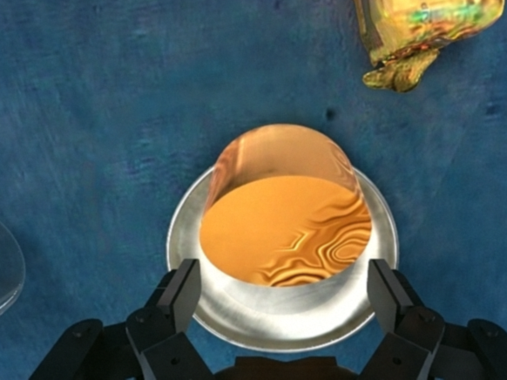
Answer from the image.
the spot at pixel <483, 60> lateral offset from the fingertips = Right 0.110 metres.
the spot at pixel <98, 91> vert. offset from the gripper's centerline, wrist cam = Up 0.091 metres.
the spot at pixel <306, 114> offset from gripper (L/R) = Right 0.013 metres.
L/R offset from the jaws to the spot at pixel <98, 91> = Left 0.104 metres.
